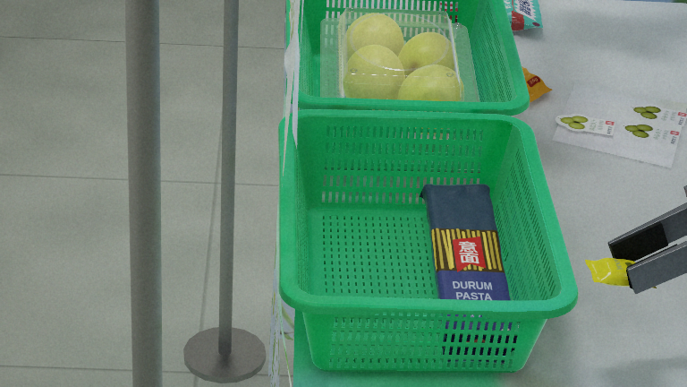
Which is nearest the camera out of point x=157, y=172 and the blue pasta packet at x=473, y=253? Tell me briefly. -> The closer one is point x=157, y=172.
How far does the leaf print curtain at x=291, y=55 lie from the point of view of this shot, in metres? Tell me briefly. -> The depth is 1.48 meters.
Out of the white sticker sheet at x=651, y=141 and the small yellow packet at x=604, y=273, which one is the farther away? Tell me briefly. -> The white sticker sheet is further.
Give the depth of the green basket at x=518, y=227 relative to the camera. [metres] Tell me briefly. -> 1.58 meters or so.
